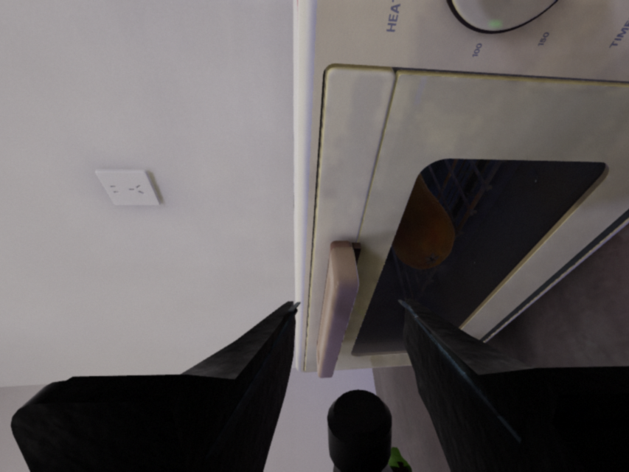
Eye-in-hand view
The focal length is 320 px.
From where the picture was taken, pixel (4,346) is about 1.13 meters away.
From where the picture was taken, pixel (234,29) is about 0.44 meters away.
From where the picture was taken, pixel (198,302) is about 0.98 meters away.
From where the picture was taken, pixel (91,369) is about 1.33 meters away.
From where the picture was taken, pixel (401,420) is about 0.62 meters away.
